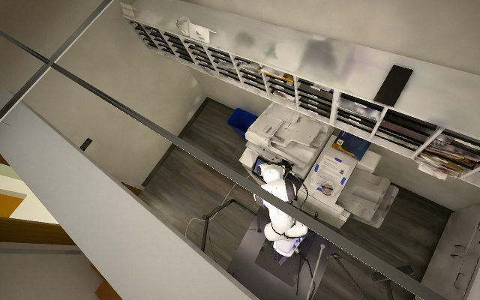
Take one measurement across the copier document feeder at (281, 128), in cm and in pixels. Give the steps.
Actual span ≈ 53.8 cm
Endpoints: (259, 117), (318, 148)
Apparent span = sqrt((318 - 259)^2 + (148 - 117)^2) = 67 px
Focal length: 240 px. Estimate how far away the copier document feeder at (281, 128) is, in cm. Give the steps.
Depth = focal length * actual span / apparent span = 240 * 53.8 / 67 = 192.7 cm
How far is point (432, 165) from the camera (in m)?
1.378
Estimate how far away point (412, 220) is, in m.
2.502
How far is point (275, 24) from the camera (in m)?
1.600
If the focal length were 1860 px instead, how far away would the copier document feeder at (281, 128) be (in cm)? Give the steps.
Depth = focal length * actual span / apparent span = 1860 * 53.8 / 67 = 1493.6 cm
